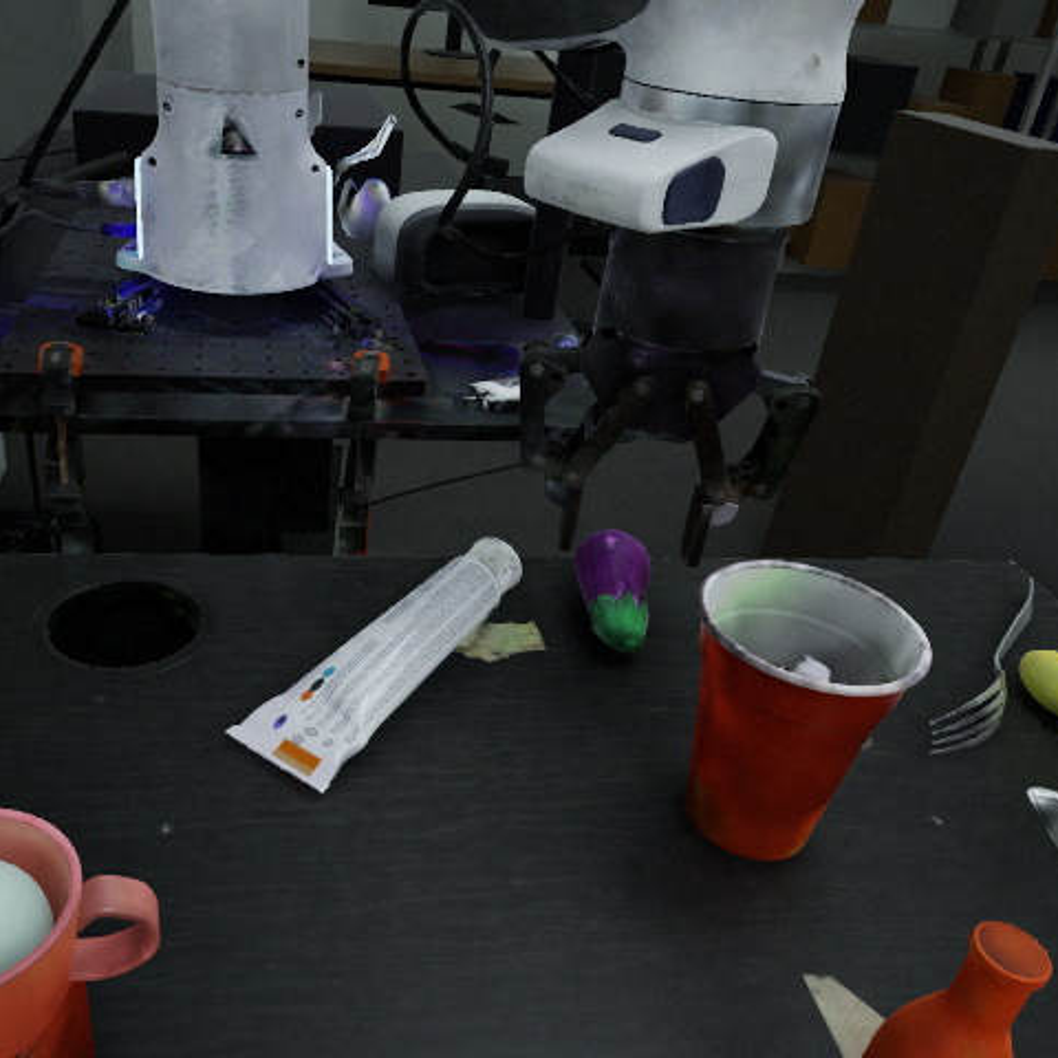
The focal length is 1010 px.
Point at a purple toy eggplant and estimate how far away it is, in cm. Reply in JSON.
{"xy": [598, 558], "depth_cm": 51.9}
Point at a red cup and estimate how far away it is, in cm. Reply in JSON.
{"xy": [783, 721], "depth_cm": 34.8}
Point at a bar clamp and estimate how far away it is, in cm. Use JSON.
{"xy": [67, 486], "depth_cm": 66.2}
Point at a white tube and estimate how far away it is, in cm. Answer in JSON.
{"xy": [417, 642], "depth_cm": 45.6}
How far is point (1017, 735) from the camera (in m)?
0.478
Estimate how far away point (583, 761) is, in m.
0.435
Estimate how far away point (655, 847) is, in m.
0.396
